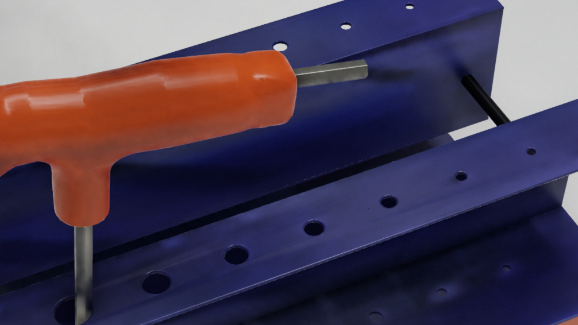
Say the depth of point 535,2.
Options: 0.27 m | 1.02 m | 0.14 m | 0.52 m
0.52 m
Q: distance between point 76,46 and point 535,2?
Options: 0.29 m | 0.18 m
0.18 m
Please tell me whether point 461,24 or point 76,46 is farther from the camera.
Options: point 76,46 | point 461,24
point 76,46
